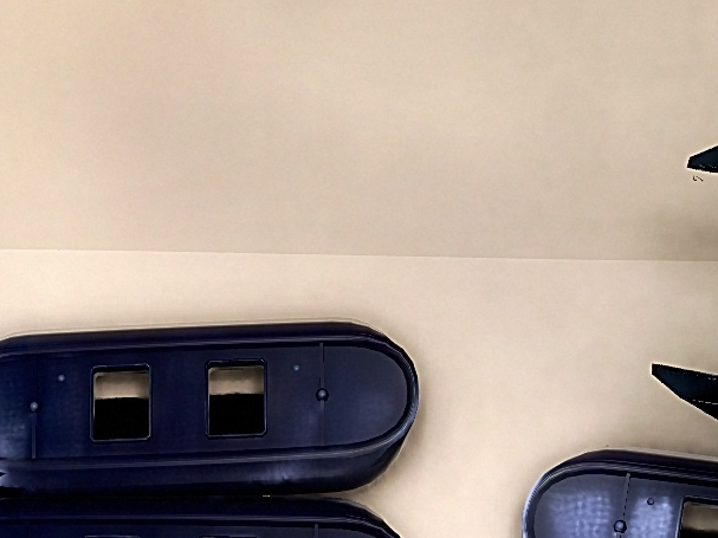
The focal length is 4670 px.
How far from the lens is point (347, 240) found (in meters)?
1.552

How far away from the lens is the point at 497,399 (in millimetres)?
1525

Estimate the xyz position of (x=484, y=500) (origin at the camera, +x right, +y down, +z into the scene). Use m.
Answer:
(0.041, 0.075, 1.512)

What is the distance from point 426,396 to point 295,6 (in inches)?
5.92

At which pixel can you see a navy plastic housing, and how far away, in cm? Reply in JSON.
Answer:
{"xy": [314, 373], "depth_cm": 151.5}

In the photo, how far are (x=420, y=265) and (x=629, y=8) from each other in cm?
11.6

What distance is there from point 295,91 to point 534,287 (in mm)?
109

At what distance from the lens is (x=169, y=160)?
1.568 m

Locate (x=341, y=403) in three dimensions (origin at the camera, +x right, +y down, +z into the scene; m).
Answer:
(-0.006, 0.044, 1.511)

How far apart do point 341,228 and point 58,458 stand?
12.5 centimetres

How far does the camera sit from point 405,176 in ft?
5.114

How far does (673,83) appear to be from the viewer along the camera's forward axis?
156.4cm

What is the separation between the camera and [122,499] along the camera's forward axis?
1509 millimetres

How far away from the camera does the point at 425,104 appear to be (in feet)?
5.146

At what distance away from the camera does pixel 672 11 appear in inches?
61.97
